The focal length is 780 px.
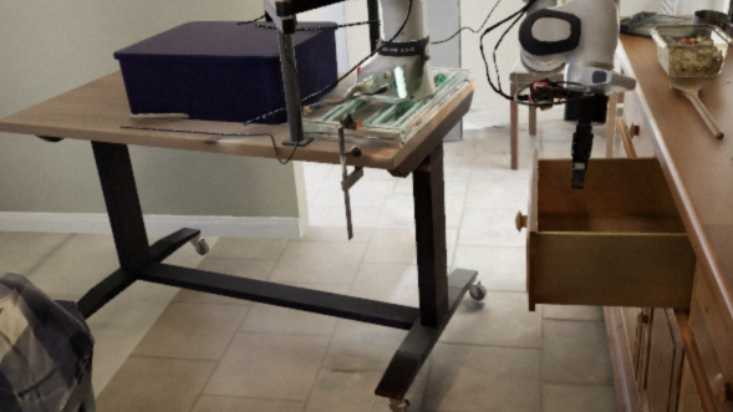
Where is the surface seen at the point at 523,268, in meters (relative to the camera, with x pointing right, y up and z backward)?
(0.537, -0.213, -2.673)

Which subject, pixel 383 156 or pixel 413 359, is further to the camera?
pixel 413 359

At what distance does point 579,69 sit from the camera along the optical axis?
4.602 ft

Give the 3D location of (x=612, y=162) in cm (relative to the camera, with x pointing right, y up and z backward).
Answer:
(49.5, 8.8, -157.3)

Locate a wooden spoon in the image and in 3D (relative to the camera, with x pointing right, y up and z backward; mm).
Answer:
[681,85], at (610, 234, -1520)

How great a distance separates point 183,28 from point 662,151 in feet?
4.83

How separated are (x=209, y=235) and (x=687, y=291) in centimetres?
211.0

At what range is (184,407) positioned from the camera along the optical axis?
2.11m

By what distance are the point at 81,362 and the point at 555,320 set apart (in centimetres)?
139.6

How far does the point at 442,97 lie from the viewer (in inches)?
76.60

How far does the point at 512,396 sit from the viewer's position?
206.5 cm

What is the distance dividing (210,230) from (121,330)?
26.24 inches

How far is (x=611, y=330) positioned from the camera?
215.1 centimetres

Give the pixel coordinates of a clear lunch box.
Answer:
[676,56]

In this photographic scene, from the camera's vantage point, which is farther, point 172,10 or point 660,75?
point 172,10

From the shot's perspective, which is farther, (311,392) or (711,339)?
(311,392)

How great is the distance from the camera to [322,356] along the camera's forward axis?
2283 mm

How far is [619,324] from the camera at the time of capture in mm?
2142

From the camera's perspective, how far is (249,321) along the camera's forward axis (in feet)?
8.14
